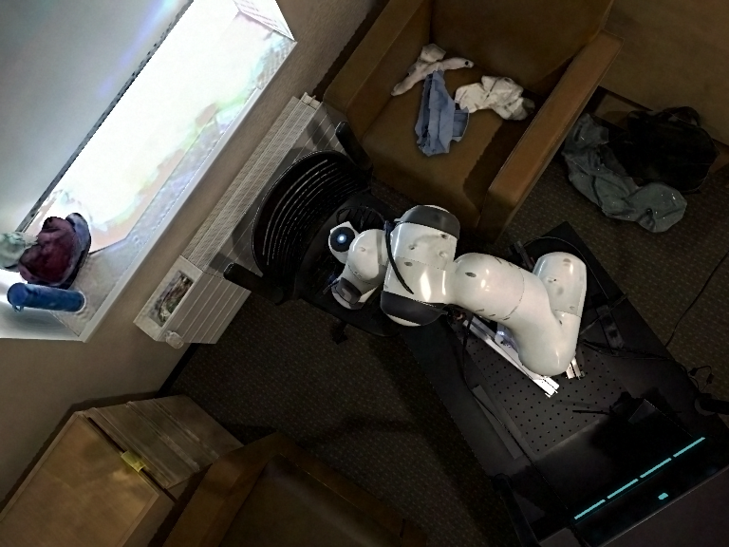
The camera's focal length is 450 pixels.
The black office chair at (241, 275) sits 1.35 metres from the camera.
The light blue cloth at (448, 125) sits 1.68 metres from the camera.
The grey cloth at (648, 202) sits 1.96 metres from the camera.
